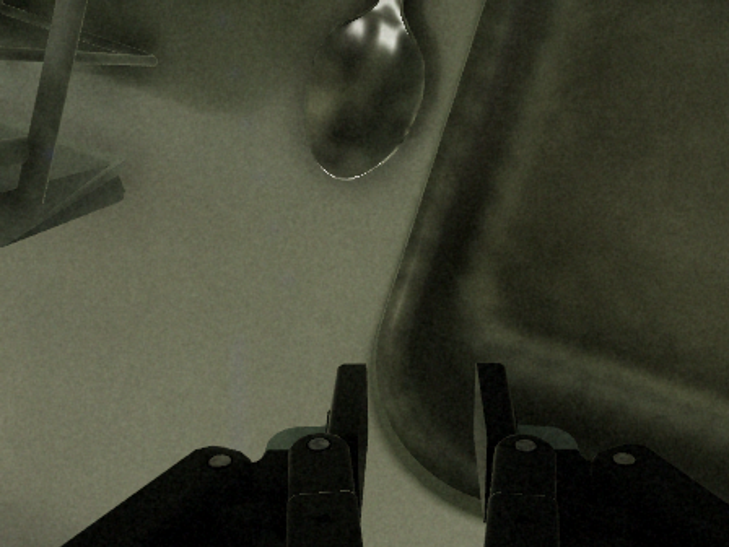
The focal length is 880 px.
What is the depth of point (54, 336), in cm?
31.4
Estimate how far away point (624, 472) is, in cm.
16.1
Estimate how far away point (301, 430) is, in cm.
18.7
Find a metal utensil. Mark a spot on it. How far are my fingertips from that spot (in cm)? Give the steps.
Where the fingertips would meet: at (420, 399), depth: about 21.7 cm
Metal utensil: at (340, 118), depth: about 27.8 cm
Ahead = object depth - fingertip depth = 27.8 - 21.7 = 6.1 cm
Right of the fingertips: about -2.5 cm
Down from the fingertips: about -8.3 cm
Total distance = sqrt(ahead^2 + right^2 + down^2) = sqrt(6.1^2 + (-2.5)^2 + (-8.3)^2) = 10.6 cm
